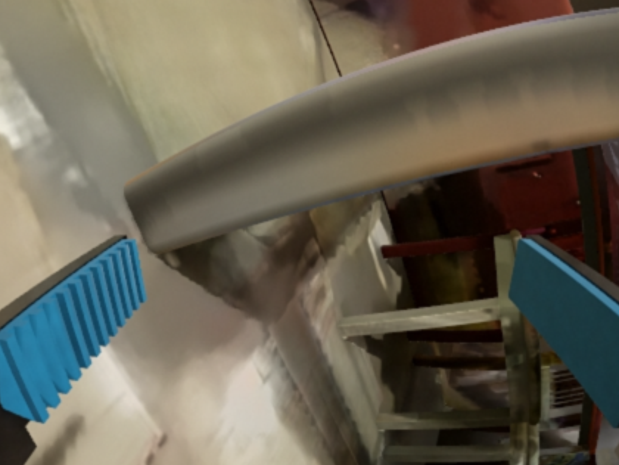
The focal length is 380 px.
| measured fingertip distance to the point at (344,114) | 0.289 metres. |
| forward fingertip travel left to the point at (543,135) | 0.222 metres. |
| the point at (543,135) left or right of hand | Right. |
